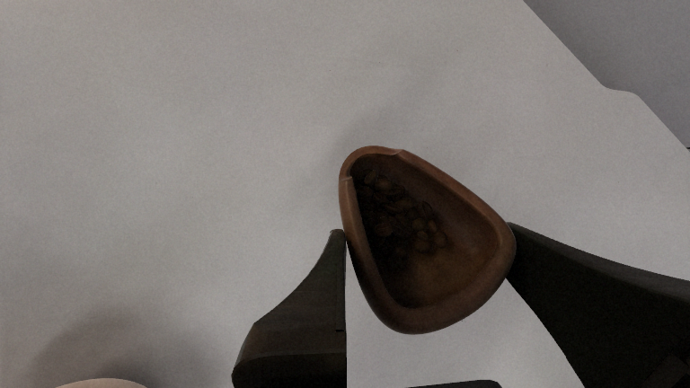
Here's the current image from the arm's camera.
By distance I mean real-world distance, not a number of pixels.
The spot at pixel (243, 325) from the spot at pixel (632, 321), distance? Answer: It's about 9.7 inches.
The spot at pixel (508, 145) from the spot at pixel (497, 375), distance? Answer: It's about 10.2 inches.
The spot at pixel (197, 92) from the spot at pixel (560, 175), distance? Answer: It's about 16.0 inches.
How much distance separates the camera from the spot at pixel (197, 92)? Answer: It's 8.5 inches away.
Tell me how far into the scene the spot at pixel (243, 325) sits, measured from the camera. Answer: About 8.5 inches from the camera.
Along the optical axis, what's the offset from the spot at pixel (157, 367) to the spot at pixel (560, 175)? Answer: Close to 3.0 inches.
